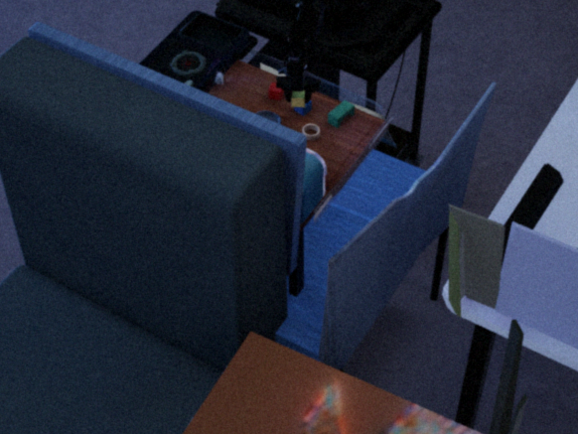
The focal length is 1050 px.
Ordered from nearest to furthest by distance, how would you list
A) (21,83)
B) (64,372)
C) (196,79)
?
1. (21,83)
2. (64,372)
3. (196,79)

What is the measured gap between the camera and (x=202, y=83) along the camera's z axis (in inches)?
97.91

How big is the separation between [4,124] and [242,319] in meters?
0.640

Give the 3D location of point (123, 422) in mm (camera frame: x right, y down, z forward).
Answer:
(-356, 442, 2254)

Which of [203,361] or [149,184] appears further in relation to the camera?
[203,361]

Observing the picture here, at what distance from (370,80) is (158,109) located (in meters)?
0.716

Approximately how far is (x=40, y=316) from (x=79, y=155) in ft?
1.712

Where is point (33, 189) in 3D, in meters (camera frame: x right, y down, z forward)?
(-0.559, -0.061, 2.288)

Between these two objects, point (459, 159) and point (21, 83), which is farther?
point (459, 159)

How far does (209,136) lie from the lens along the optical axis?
6.587ft

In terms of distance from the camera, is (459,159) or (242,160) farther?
(459,159)

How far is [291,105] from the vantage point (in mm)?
2426

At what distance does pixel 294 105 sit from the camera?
7.952ft

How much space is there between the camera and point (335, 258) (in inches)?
80.90

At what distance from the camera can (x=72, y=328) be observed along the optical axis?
2.415 metres

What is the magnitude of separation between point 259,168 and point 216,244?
18.3 cm

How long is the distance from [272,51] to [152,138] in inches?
40.01

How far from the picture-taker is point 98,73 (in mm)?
2129

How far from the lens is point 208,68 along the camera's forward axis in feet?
8.275

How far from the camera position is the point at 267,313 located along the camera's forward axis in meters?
2.288

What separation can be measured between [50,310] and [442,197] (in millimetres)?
960

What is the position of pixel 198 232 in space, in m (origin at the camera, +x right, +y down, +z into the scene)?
(-0.176, 0.031, 2.037)

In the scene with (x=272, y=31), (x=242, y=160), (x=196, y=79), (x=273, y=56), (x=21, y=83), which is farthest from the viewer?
(x=273, y=56)
